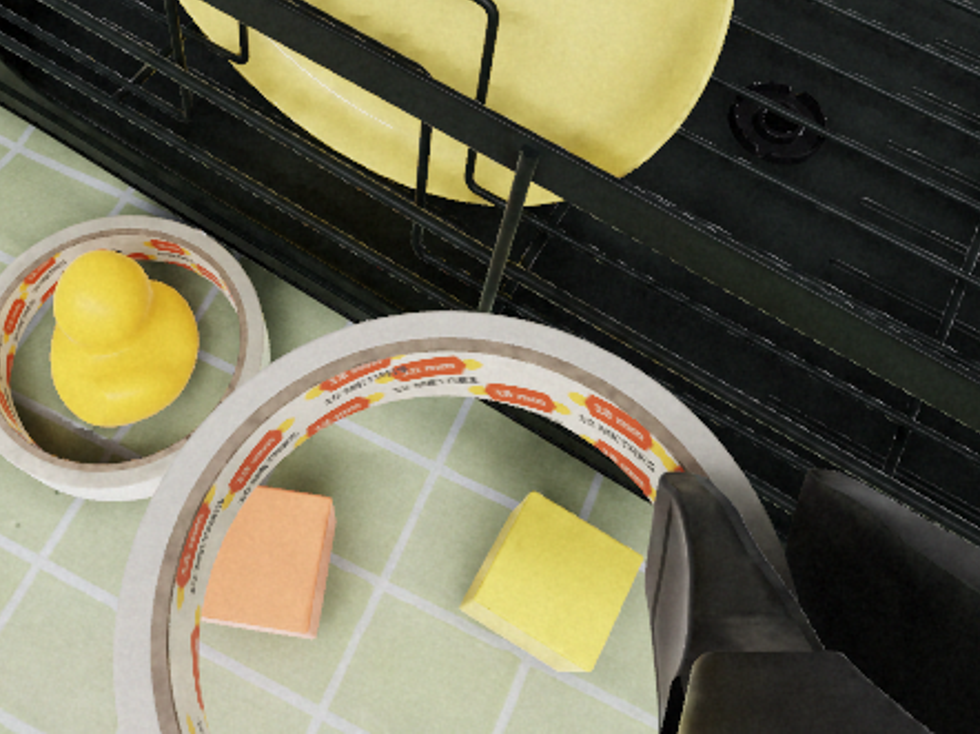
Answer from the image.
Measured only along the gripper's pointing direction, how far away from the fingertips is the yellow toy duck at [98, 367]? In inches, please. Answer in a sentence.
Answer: Looking down the gripper's axis, the fingertips are behind the yellow toy duck at [98, 367] by 4.7 inches.
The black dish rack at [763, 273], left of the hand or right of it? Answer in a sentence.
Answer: To bring the tool in line with the black dish rack, nudge it right.
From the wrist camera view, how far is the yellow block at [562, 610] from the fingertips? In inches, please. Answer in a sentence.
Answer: The Euclidean distance from the gripper fingertips to the yellow block at [562, 610] is 4.0 inches.
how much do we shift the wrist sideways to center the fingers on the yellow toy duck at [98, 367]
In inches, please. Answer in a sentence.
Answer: The left/right displacement of the yellow toy duck at [98, 367] relative to the tool tip is 5.5 inches to the left.
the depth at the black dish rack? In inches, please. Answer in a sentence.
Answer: Looking through the camera, the black dish rack is about 5.7 inches away.
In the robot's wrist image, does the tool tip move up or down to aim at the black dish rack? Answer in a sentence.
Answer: To aim directly at the black dish rack, the end effector must shift, in its own camera frame, up.
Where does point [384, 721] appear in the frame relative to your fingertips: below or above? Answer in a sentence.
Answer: In the frame, point [384, 721] is below the fingertips.
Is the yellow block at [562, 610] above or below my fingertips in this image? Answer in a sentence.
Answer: In the image, the yellow block at [562, 610] is below the fingertips.
